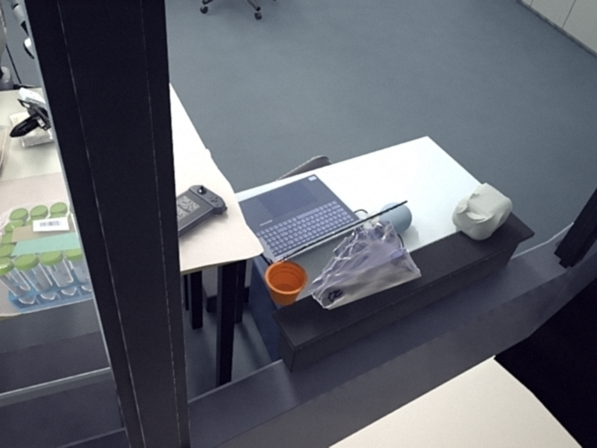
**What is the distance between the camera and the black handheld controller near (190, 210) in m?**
About 1.35 m.

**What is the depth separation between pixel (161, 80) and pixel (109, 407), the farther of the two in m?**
About 0.97 m.

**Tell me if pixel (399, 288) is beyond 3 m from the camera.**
No.

